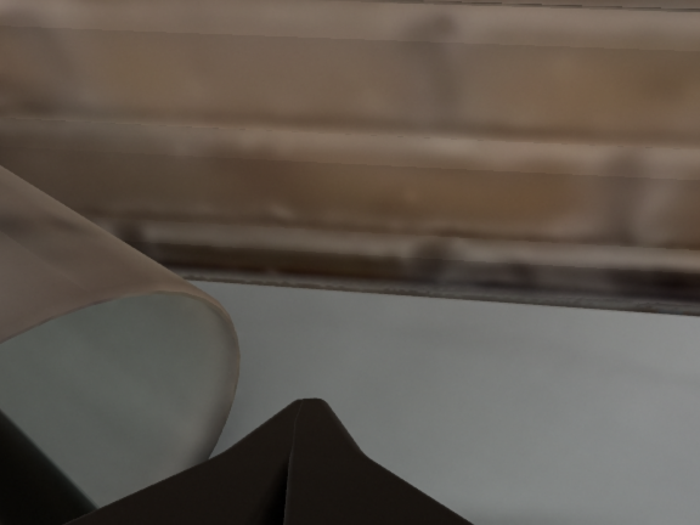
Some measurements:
<question>The spot at column 641, row 92 is less than 22 centimetres from camera, true? Reply YES or NO.</question>
<answer>NO</answer>
<question>Is the spot at column 187, row 108 in front of the spot at column 565, row 284, as seen from the camera? Reply YES or NO.</question>
<answer>YES</answer>
<question>How far apart are the spot at column 299, row 244 and the spot at column 570, row 178 in real space, point to point?</question>
<answer>11.3 centimetres</answer>
<question>i need the depth for the spot at column 315, row 96</question>
<answer>32.4 centimetres</answer>
